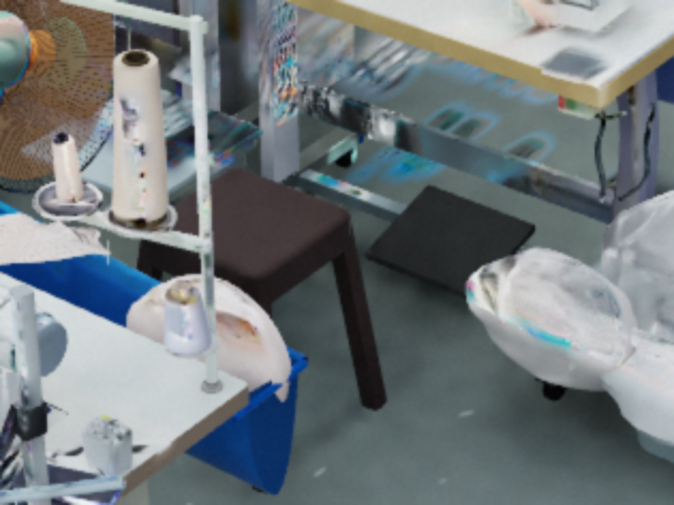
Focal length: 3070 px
the tall thread cone @ [138, 110] len:
0.28 m.
width of the tall thread cone @ [138, 110] in scene:
0.08 m.
the tall thread cone @ [138, 110] z distance from camera:
4.57 m.
distance the tall thread cone @ [138, 110] to the blue bin @ [255, 452]:
0.66 m.
